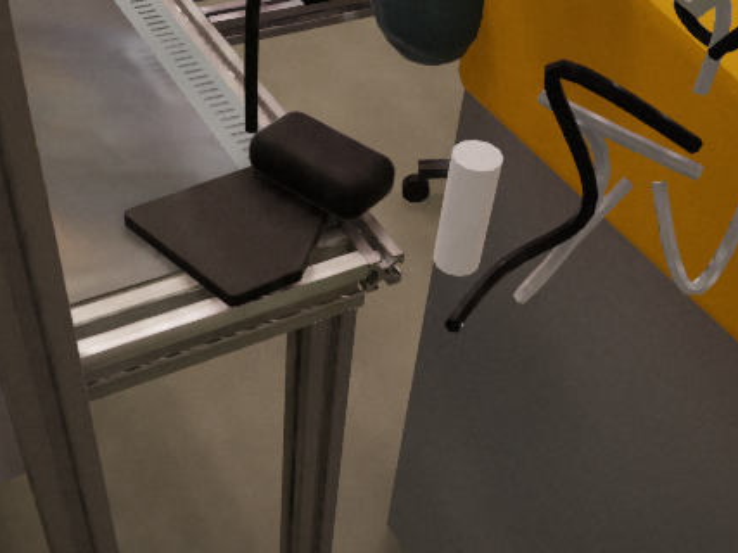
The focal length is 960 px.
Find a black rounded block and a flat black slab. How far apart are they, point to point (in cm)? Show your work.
Black rounded block: at (336, 165), depth ≈ 67.4 cm
Flat black slab: at (239, 254), depth ≈ 65.3 cm
Offset across the image ≈ 9.2 cm
Depth offset = 67.4 − 65.3 = 2.1 cm
Straight-line distance = √(offset across the image² + depth offset²) = √(9.2² + 2.1²) = 9.4 cm
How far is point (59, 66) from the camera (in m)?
0.812
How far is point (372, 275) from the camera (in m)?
0.702
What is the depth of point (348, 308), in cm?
70.3
